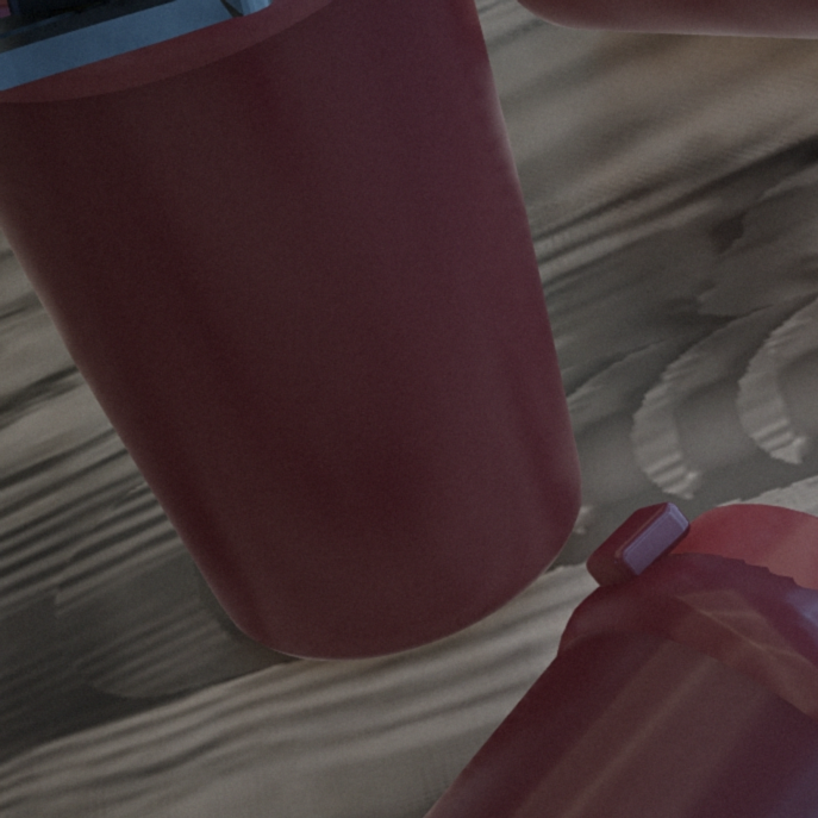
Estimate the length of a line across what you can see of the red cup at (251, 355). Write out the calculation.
True size ≈ 7.0 cm
Opposite edges: (94, 395), (541, 282)
Size in the image = √((541 − 94)² + (395 − 282)²) = 461 px
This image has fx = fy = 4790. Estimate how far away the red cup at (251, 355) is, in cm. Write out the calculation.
Depth = focal length × true size ÷ size in the image = 4790 × 7.0 ÷ 461 = 72.7 cm
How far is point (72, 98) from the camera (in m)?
0.671
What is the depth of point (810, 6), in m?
0.827
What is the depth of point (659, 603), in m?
0.574
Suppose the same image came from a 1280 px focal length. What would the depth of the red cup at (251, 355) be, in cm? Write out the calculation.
Depth = focal length × true size ÷ size in the image = 1280 × 7.0 ÷ 461 = 19.4 cm
